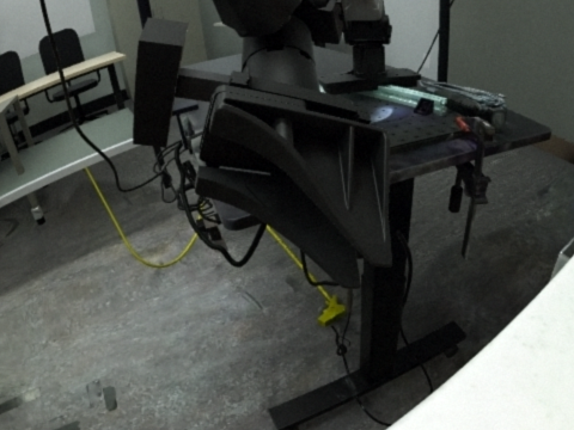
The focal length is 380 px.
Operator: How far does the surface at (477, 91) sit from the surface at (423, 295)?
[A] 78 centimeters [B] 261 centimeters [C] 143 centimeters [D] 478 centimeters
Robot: [A]
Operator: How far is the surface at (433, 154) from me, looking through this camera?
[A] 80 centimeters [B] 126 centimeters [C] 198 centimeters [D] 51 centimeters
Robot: [D]
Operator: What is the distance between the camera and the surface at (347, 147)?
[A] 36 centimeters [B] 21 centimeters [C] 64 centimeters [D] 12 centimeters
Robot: [B]
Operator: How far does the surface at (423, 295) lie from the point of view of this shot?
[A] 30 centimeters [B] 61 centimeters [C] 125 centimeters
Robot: [C]
